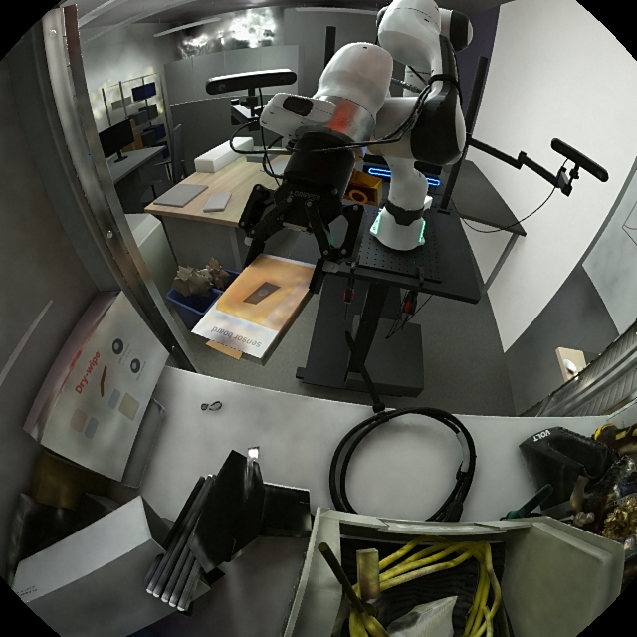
Determine whether the small orange printed box at column 279, row 281 is positioned farther from the camera than the black ribbed heat sink at column 236, row 503.
yes
Work out how far the black coiled cable at column 469, row 462 is from point column 66, row 278. A rough figure will do.
43 cm
Relative to the camera, is point column 145, row 244 farther off than the yellow cables at column 362, row 612?
yes
How much more depth does point column 363, row 184 have than the black coiled cable at column 469, row 462? A rough figure will do.
10 cm
What's the front-to-back distance from point column 19, row 390 to point column 66, row 278, relative to the camera? A rough figure will do.
5 cm
